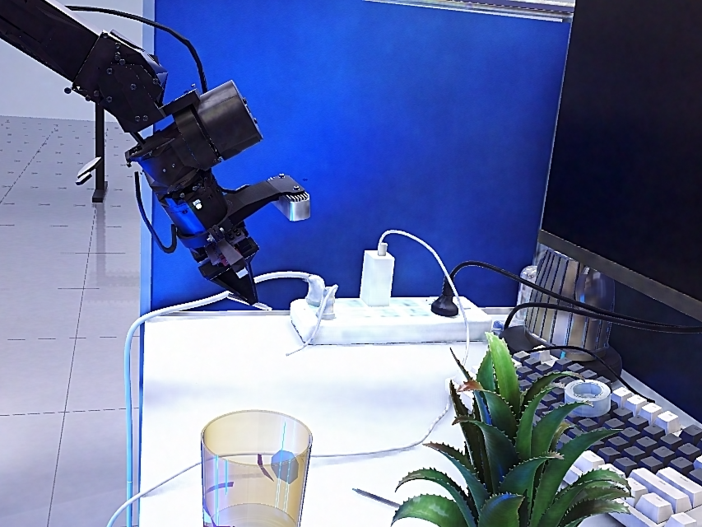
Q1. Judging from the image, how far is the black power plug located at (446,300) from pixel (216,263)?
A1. 39.0 centimetres or so.

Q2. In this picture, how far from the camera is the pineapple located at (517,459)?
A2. That's 29.6 centimetres.

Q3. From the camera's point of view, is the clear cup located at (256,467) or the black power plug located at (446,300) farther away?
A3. The black power plug, I'd say.

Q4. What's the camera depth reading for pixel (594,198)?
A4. The camera is 74.8 centimetres from pixel (594,198).

